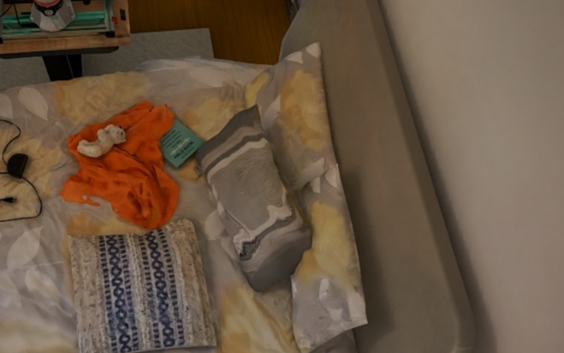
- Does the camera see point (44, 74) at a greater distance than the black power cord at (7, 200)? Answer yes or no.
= yes
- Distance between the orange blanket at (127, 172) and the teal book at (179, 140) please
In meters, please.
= 0.27
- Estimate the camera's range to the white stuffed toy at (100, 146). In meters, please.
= 2.95
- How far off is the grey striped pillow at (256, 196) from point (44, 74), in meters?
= 1.77
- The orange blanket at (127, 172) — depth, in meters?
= 2.95
